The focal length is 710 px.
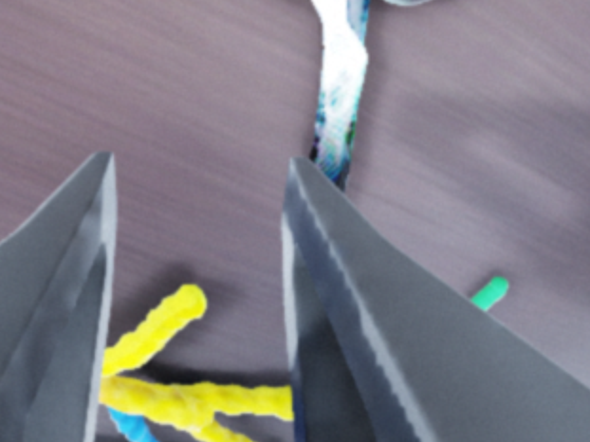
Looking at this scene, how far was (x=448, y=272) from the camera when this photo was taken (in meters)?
0.224

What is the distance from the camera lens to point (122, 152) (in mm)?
180

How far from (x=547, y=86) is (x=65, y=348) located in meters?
0.136

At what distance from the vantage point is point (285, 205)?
0.120 meters

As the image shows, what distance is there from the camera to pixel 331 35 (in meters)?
0.156

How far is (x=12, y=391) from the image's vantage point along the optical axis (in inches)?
2.28

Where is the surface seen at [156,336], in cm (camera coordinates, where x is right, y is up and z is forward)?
(-4.2, -3.6, 21.4)

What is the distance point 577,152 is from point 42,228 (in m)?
0.160

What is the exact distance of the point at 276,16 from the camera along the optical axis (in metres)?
0.156

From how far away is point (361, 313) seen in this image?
7.3cm

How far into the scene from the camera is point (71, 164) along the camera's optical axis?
18.1 centimetres

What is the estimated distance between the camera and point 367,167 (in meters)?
0.190

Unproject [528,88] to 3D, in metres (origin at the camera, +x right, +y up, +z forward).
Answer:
(0.061, 0.033, 0.177)

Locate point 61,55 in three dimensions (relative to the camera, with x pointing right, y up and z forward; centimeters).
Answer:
(-5.5, 3.8, 15.8)
